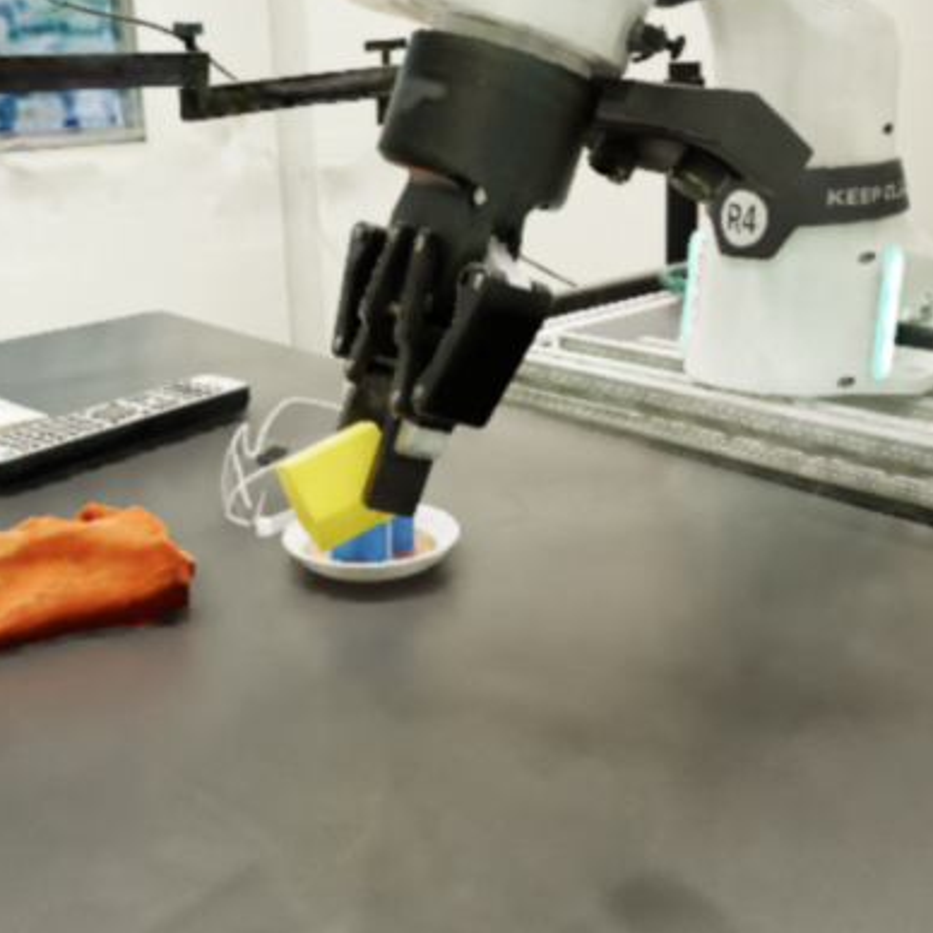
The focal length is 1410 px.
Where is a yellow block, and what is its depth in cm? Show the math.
Location: (335, 477)
Edge pixels: (322, 442), (366, 531)
Span in the image = √((366 − 322)² + (531 − 442)²) = 99 px
Actual span ≈ 4.0 cm
Depth = focal length × actual span ÷ span in the image = 1410 × 4.0 ÷ 99 = 57.0 cm
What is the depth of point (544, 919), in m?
0.420
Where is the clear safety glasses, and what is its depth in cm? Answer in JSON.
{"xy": [321, 424], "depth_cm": 84.5}
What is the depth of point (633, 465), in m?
0.807
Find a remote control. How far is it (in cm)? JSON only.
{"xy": [152, 412], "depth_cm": 89.4}
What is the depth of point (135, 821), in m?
0.484
